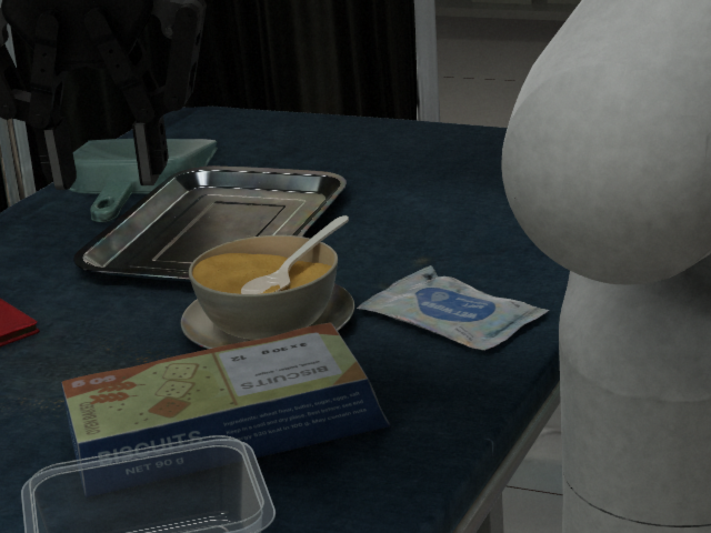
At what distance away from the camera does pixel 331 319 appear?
1.33m

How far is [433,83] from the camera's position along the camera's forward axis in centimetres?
199.0

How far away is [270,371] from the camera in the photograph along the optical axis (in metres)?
1.16

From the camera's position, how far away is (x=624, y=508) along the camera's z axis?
76.9 cm

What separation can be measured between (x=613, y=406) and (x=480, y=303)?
0.56 m

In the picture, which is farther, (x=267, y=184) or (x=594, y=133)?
(x=267, y=184)

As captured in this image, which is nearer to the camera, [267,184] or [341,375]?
[341,375]

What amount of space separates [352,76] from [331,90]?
0.03 metres

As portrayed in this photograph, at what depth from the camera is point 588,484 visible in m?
0.78

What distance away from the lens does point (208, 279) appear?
1301mm

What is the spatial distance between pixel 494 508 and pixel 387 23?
0.58 meters

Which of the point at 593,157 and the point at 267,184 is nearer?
the point at 593,157

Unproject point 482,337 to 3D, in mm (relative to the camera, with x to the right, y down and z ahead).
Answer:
(98, 55, 1273)

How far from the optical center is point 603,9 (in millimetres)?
652

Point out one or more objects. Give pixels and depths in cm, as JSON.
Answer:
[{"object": "white spoon", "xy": [283, 278], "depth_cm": 130.5}, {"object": "off-white bowl", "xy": [270, 307], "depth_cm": 125.4}, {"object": "metal tray", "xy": [159, 233], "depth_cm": 152.3}]

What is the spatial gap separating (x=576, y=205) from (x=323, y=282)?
0.65 metres

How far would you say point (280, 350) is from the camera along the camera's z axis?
118.8 cm

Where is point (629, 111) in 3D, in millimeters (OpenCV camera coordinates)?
(103, -58, 618)
